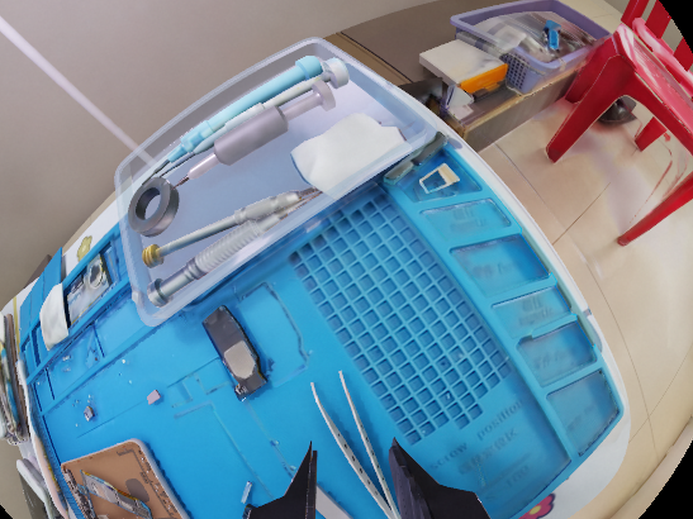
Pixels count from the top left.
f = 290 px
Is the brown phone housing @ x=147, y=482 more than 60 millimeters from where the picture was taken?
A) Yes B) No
A)
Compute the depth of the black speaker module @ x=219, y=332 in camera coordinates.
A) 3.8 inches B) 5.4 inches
B)
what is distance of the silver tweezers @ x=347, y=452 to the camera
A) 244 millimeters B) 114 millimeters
B)
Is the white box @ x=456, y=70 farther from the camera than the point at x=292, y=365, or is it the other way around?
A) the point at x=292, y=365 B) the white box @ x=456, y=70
B)
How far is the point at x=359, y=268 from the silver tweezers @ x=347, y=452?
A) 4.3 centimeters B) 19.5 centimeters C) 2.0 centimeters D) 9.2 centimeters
D)
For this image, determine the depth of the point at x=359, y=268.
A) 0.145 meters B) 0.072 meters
A)
